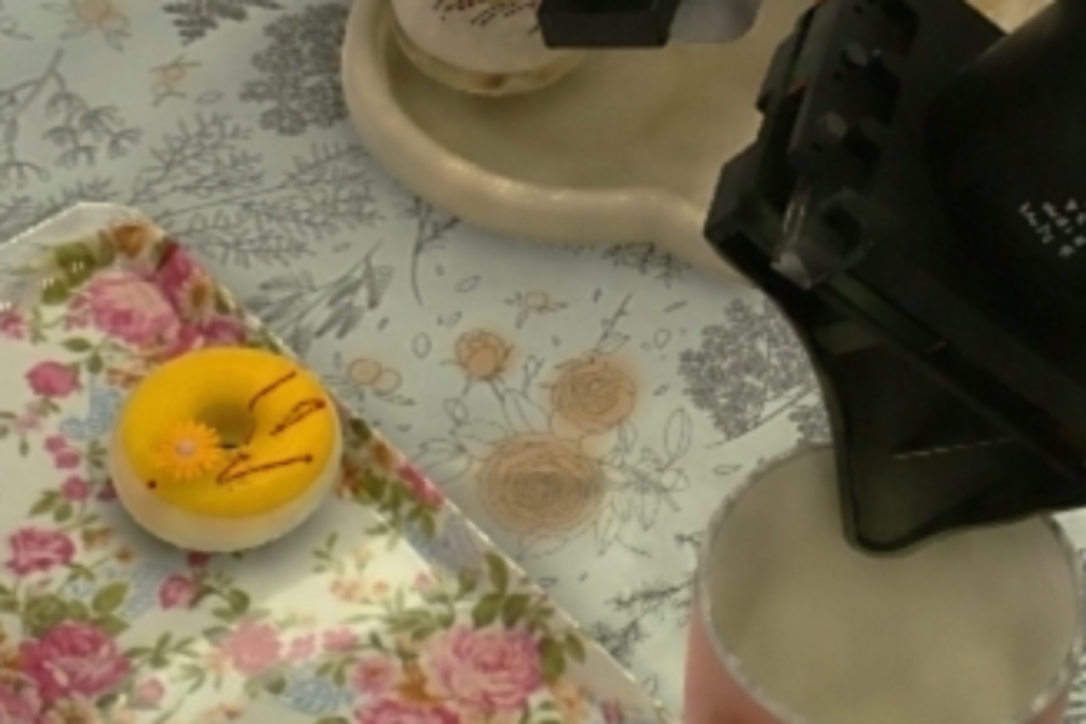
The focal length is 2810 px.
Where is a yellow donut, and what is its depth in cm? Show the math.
Pixel: (171, 406)
Edges: (110, 450), (342, 450)
Span in the image = 342 - 110 = 232 px
Real span ≈ 6.8 cm
Distance from the camera = focal length * real span / span in the image = 2810 * 6.8 / 232 = 82.4 cm
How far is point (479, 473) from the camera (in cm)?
88.5
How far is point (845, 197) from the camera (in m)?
0.517
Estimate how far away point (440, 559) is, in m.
0.852
